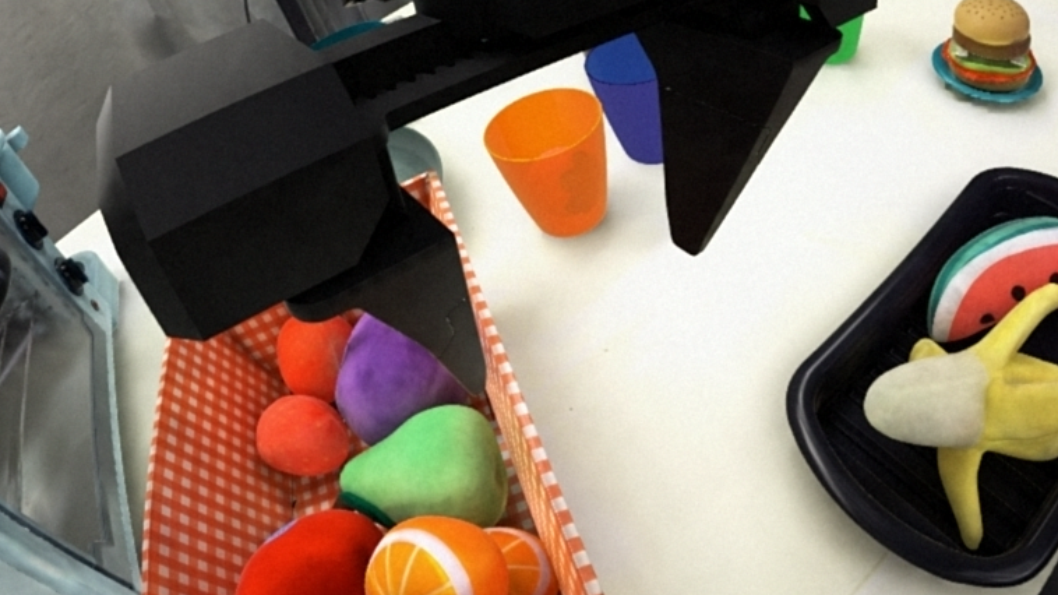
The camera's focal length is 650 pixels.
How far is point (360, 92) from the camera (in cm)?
11.1
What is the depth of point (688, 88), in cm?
16.8
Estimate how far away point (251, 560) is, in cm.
23.5
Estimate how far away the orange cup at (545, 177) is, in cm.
43.8
